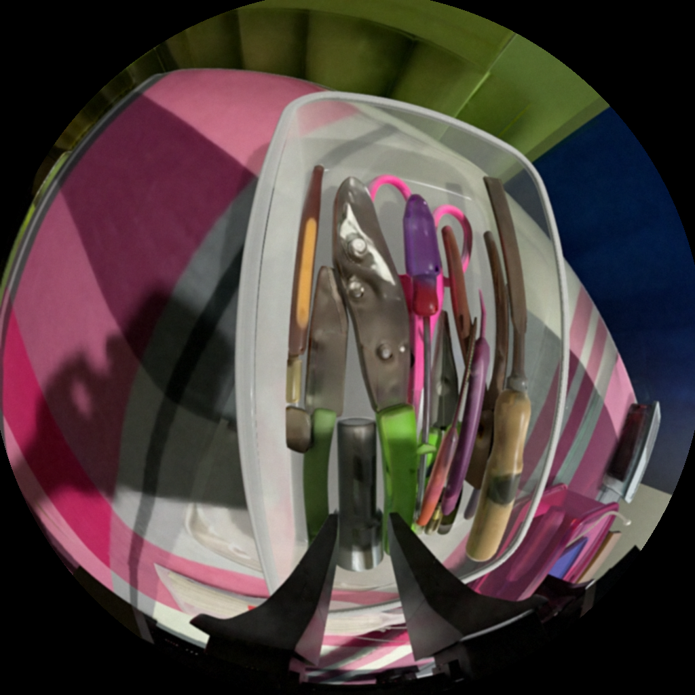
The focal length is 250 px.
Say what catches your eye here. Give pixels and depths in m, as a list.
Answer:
- dark metallic stepped cylinder (356, 548): 0.104 m
- wood handled chisel (505, 471): 0.105 m
- purple handled screwdriver (417, 254): 0.115 m

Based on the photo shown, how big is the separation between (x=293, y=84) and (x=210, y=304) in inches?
8.56

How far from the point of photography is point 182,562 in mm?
119

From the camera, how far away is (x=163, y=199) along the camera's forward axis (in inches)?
4.63

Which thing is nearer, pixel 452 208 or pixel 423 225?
pixel 423 225

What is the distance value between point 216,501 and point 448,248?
218 mm

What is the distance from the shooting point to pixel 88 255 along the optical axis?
10.7 cm

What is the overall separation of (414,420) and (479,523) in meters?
0.09

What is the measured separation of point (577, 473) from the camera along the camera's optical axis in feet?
0.58

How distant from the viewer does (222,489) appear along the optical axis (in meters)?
0.13

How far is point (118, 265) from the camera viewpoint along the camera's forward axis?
0.11 meters

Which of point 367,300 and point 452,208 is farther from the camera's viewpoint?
point 452,208

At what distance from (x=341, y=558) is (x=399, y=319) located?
0.457 ft

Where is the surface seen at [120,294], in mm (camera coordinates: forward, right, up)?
(115, -155, 36)

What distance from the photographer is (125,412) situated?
4.56 inches

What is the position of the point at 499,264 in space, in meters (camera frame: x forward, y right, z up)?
(0.138, 0.102, 0.056)

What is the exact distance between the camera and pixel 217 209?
0.12m
